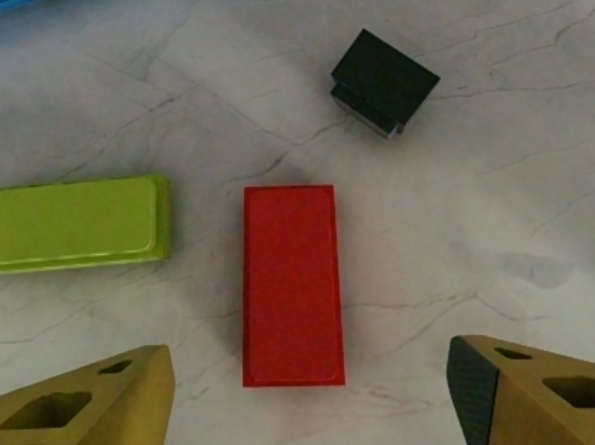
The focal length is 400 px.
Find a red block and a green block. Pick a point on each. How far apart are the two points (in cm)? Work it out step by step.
Red block: at (283, 293), depth: about 12.4 cm
Green block: at (100, 238), depth: about 14.0 cm
Offset in the image plane: about 6.6 cm
Depth offset = 14.0 - 12.4 = 1.6 cm
Straight-line distance = sqrt(offset in the image plane^2 + depth offset^2) = sqrt(6.6^2 + 1.6^2) = 6.8 cm
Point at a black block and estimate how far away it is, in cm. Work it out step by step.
Pixel: (387, 73)
Edge pixels: (341, 58), (418, 112)
Size in the image = sqrt((418 - 341)^2 + (112 - 58)^2) = 94 px
Physical size: about 3.2 cm
Distance = focal length * physical size / size in the image = 400 * 3.2 / 94 = 13.6 cm
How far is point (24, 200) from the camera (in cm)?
14.4
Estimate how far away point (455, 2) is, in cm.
18.2
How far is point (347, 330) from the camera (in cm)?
14.3
